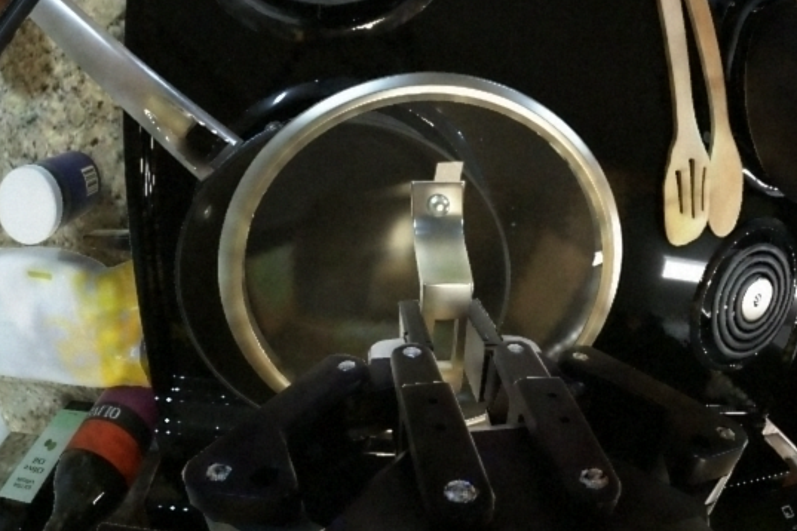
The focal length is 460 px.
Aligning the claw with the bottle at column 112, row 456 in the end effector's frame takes 241mm left and 175mm down.
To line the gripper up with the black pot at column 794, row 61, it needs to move 305mm right.
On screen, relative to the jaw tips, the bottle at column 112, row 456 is lower.
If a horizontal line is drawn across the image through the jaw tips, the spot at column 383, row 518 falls below it.
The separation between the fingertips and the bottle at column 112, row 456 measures 318mm.
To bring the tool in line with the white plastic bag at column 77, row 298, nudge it left.
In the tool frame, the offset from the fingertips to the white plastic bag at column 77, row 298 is 275mm left, 58mm down and 179mm forward.
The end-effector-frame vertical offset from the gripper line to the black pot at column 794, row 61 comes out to 170mm up.
